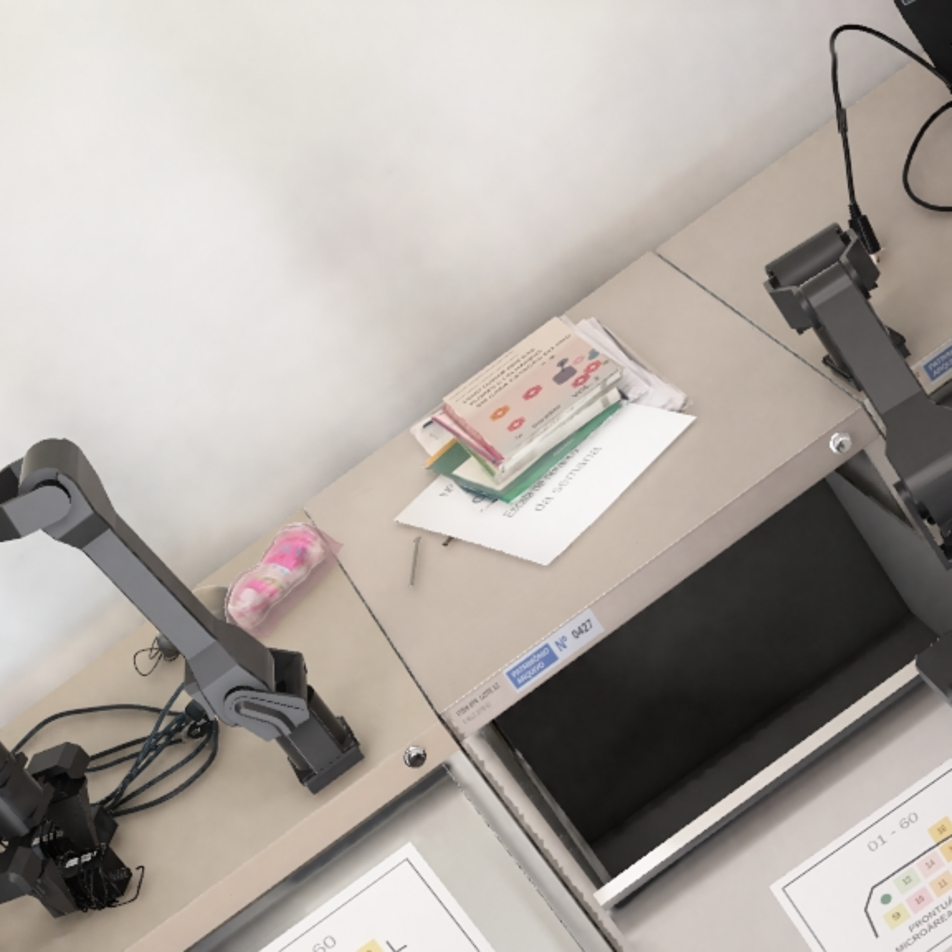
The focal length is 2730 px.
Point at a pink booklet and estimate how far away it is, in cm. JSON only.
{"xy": [519, 414], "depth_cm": 278.9}
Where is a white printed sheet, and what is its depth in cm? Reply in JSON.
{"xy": [499, 524], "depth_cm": 269.2}
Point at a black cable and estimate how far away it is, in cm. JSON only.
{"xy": [194, 736], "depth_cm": 266.7}
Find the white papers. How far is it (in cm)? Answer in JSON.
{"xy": [635, 364], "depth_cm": 280.3}
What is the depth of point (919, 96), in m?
2.92
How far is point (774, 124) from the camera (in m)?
3.02
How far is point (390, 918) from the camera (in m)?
2.53
